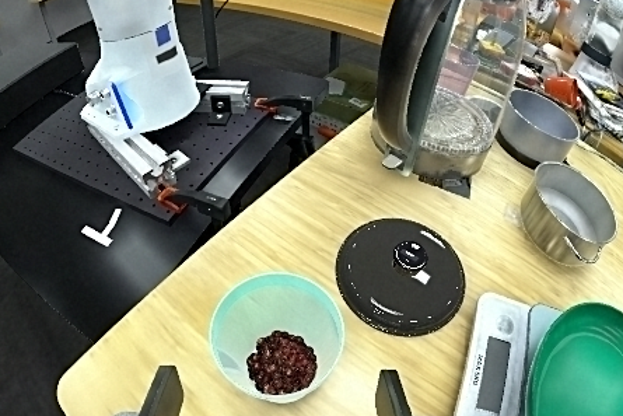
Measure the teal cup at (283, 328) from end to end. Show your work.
True size ≈ 7.7 cm
Edges: (231, 381), (323, 289)
Apparent size = sqrt((323 - 231)^2 + (381 - 289)^2) = 130 px
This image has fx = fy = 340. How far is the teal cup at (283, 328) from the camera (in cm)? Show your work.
Distance = focal length * true size / apparent size = 340 * 7.7 / 130 = 20.1 cm
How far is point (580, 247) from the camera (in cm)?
25.8
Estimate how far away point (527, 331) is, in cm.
23.3
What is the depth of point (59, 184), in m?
0.46
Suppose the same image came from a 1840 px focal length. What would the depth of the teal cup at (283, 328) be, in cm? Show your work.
Distance = focal length * true size / apparent size = 1840 * 7.7 / 130 = 109.0 cm
